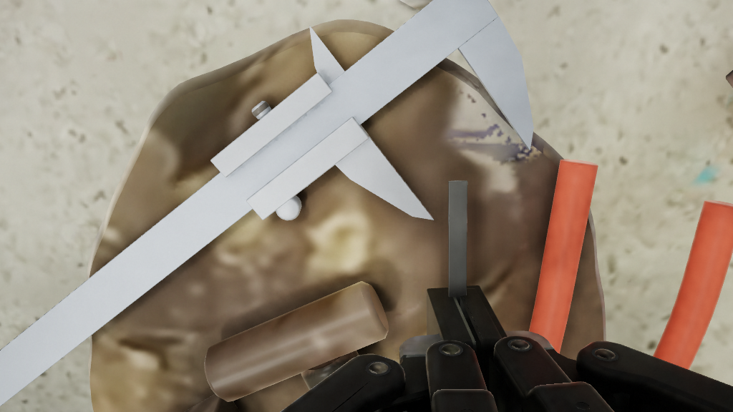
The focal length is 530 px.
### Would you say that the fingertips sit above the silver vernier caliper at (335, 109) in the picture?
No.

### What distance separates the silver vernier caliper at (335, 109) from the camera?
168 mm.

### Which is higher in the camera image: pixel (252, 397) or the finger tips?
The finger tips.

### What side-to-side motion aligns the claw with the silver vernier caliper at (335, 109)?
Left: 38 mm.

